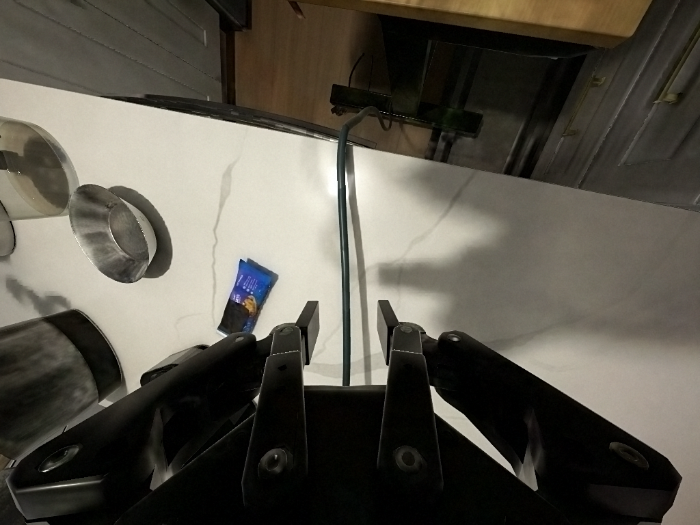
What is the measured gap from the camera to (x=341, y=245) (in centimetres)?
20.8

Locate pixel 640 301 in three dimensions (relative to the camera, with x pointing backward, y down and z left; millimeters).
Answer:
(-195, 35, -267)

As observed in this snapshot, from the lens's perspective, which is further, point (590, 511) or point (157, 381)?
point (157, 381)

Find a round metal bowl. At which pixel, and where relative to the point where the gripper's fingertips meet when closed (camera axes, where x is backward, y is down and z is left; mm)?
[96, 210], offset (-157, -107, 357)

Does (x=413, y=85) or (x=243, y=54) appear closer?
(x=413, y=85)

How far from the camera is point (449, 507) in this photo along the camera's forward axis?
0.128 ft

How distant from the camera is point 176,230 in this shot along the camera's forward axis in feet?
0.954

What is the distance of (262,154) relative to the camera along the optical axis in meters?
0.232

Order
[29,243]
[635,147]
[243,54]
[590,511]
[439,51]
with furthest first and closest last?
[243,54] → [439,51] → [635,147] → [29,243] → [590,511]

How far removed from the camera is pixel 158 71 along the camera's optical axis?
0.740 metres

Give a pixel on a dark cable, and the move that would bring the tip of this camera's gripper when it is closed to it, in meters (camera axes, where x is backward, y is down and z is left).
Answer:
[345,258], offset (-0.066, -0.038, 0.003)

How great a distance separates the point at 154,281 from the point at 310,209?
29.1cm

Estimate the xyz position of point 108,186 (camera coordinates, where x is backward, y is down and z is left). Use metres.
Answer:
(-0.294, -0.105, 0.335)

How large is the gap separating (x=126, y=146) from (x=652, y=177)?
2.908 ft

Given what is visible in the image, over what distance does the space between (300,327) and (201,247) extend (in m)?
0.264

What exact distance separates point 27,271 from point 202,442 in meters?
0.649

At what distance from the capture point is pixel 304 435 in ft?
0.150

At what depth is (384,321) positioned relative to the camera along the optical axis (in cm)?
11.1

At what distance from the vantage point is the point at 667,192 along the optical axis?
38.5cm

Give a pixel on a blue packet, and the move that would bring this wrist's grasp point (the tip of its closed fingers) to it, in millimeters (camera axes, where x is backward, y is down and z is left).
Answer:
[253,291], offset (-136, 4, 125)
